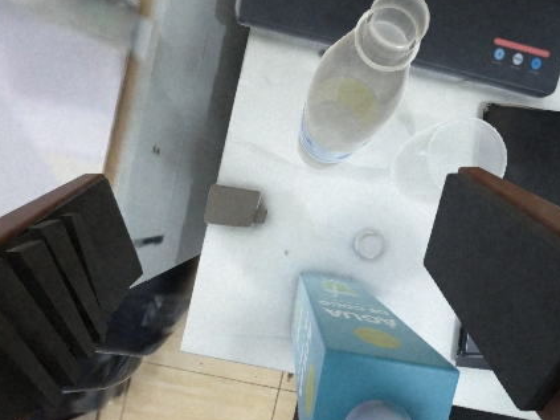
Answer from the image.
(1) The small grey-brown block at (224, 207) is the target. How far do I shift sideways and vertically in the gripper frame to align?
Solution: 2.9 inches left; 4.7 inches down
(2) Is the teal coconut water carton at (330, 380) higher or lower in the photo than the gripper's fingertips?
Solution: Lower
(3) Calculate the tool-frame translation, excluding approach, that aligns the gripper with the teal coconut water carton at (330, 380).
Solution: 0.9 inches right; 4.5 inches down
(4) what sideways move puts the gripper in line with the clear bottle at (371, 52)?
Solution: 1.6 inches right
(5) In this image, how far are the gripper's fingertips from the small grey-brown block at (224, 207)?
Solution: About 10.8 inches
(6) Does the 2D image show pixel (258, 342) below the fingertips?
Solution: Yes
